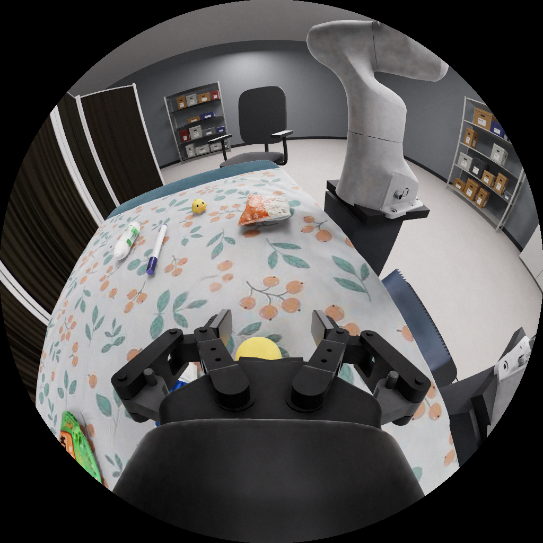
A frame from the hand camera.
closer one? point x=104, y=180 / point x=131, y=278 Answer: Point x=131, y=278
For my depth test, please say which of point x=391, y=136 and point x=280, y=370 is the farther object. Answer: Point x=391, y=136
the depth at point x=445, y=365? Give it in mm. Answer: 522 mm
